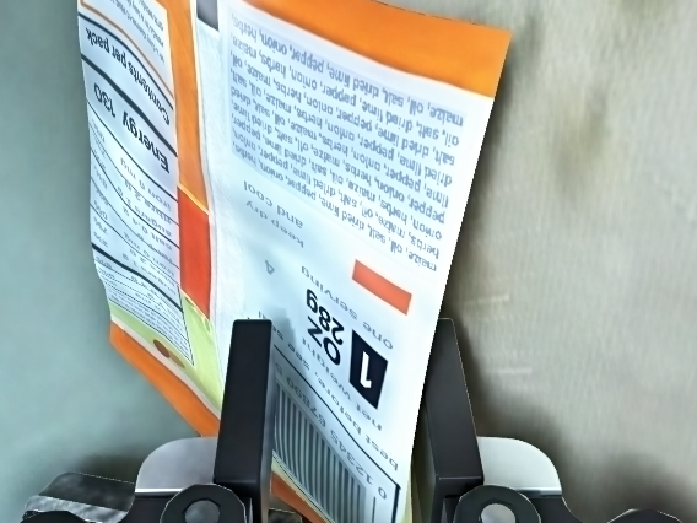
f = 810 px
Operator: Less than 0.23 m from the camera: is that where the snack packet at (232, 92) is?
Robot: Yep
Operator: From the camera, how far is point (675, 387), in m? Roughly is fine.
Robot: Maybe 0.12 m.
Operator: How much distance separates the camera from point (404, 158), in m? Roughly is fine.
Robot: Roughly 0.12 m.
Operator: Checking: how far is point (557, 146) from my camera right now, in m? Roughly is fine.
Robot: Looks like 0.12 m.
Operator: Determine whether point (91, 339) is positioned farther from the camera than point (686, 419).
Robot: Yep
